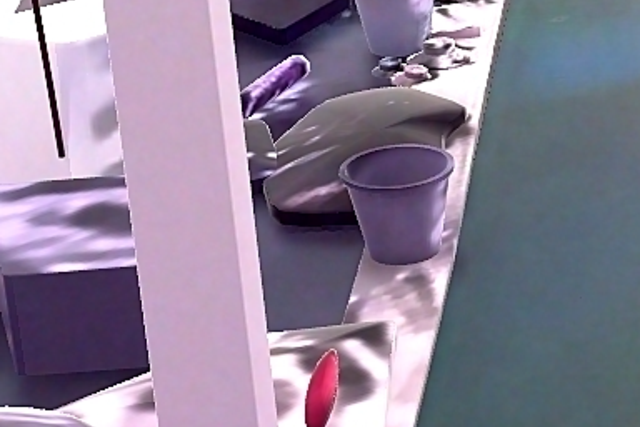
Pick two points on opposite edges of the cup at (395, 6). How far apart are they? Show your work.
Actual size: about 5.3 cm
Edge pixels: (356, 6), (432, 6)
Apparent size = 432 - 356 = 76 px
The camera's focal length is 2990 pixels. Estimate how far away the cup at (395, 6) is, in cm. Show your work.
Distance = focal length * actual size / apparent size = 2990 * 5.3 / 76 = 208.5 cm
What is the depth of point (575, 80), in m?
2.056
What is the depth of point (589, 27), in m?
2.156
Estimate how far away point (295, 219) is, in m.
1.832
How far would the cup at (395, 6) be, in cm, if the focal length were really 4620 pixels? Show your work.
Distance = focal length * actual size / apparent size = 4620 * 5.3 / 76 = 322.2 cm
